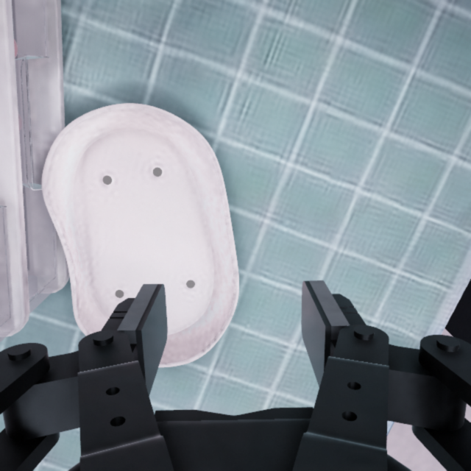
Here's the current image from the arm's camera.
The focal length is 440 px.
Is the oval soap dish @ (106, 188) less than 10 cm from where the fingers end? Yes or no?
no
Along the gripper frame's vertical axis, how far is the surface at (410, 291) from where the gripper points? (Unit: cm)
down: 4.9 cm
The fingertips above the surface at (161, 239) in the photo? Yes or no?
no
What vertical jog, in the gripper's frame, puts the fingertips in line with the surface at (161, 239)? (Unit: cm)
down: 1.2 cm
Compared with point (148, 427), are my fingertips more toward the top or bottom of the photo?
top
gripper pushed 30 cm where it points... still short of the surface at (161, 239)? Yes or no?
no
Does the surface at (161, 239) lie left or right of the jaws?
left
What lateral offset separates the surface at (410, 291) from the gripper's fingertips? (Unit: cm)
right: 12.0 cm
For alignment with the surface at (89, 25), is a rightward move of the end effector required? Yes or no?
no
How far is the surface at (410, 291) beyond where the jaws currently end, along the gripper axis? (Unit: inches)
5.4 in
